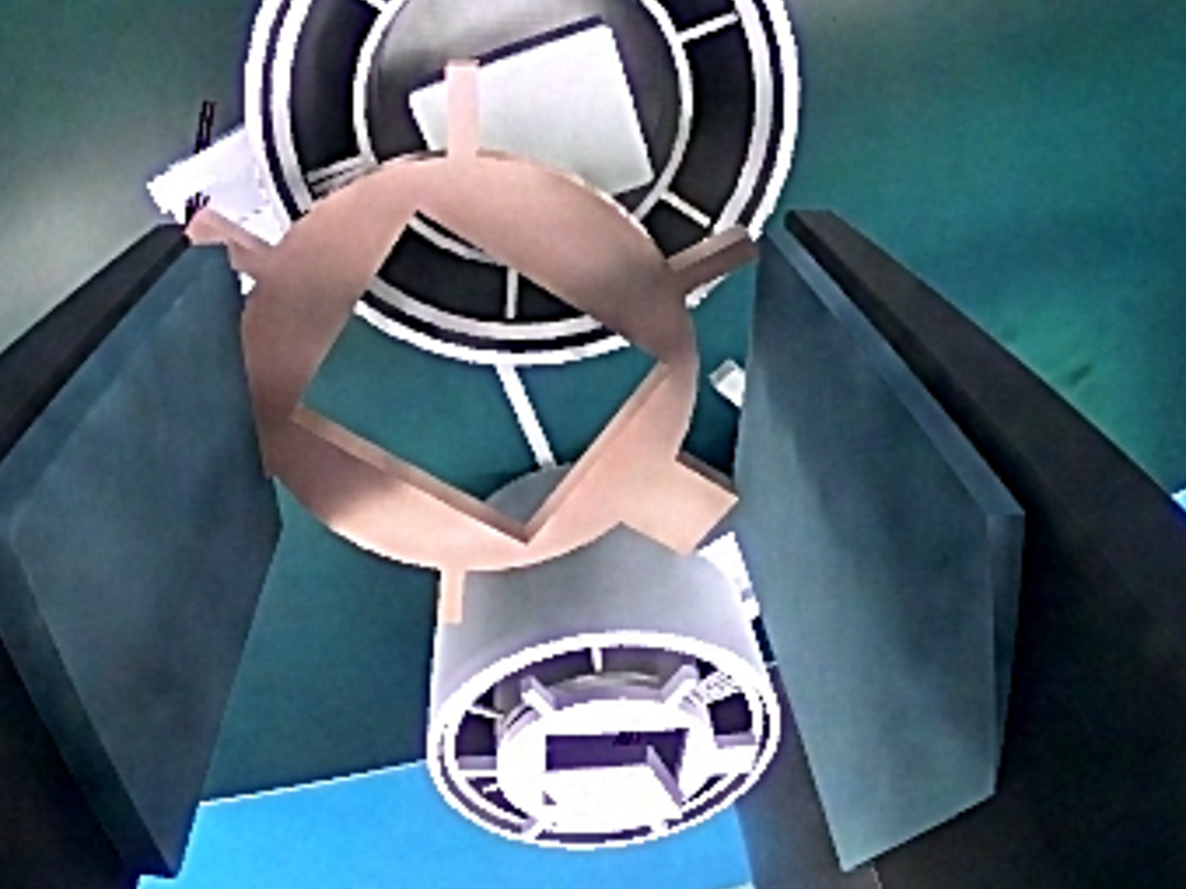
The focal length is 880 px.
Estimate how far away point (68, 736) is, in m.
0.039
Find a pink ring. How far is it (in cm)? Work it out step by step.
Position in the image: (327, 470)
Opposite edges: (252, 411), (754, 246)
Span in pixels = √((754 − 252)² + (411 − 246)²) = 528 px
True span ≈ 4.3 cm
Distance from the camera = focal length × true span / span in pixels = 880 × 4.3 / 528 = 7.2 cm
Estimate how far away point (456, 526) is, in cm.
7.6
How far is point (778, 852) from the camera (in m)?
0.274
